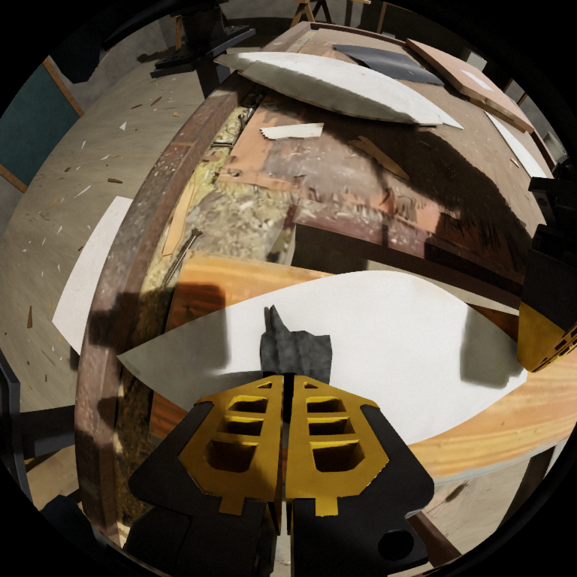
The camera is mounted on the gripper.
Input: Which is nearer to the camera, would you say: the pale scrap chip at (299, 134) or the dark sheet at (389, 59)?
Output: pale scrap chip
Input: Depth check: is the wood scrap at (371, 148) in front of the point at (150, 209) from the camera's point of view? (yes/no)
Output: No
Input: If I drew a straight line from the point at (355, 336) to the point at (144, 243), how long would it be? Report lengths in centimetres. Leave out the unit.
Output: 12.7
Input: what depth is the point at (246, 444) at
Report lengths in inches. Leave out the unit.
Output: 1.7
